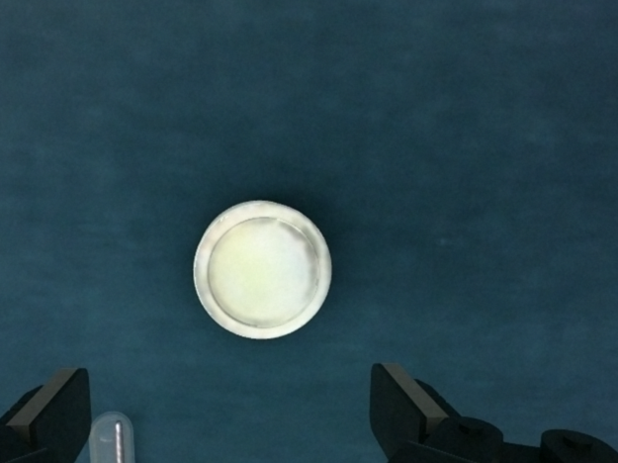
Question: For alignment with the white round lid @ [274, 251], how much vertical motion in the tool frame does the gripper need, in cm? Format: JSON Count down as positive.
Answer: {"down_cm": -3.6}

Question: Is the white round lid @ [274, 251] on the gripper's right or left side? Format: JSON
Answer: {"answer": "right"}

Question: Is pixel [495, 214] left or right of the gripper, and by how much, in cm? Format: JSON Count left as positive.
Answer: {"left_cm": -13.0}

Question: Can you confirm the jaws are lined up with pixel [15, 191] to within 5 cm? Format: JSON
Answer: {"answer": false}

Question: Point the gripper at pixel [495, 214]: going by the camera picture, up or down? Format: JSON
Answer: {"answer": "up"}

Question: Along the approach direction, how far must the gripper still advance to reach the white round lid @ [274, 251], in cm? Format: JSON
Answer: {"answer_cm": 5.8}

Question: How far ahead of your fingertips is pixel [15, 191], counting only the way the gripper faces, in cm? Format: JSON
Answer: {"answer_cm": 8.6}

Question: How much reach is still needed along the approach axis to get level with pixel [495, 214], in cm? Format: JSON
Answer: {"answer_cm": 9.0}

